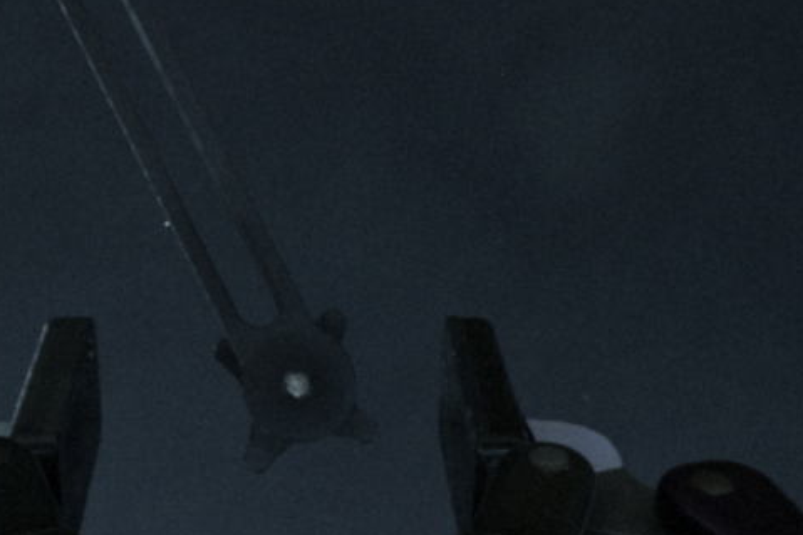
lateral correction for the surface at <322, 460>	right
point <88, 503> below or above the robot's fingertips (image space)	below
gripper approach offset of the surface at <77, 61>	33 centimetres
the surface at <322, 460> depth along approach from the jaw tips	25 centimetres
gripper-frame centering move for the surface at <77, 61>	8 centimetres to the left; 5 centimetres down
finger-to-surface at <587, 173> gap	34 centimetres
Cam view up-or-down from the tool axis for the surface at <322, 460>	down
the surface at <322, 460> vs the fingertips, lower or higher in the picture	lower
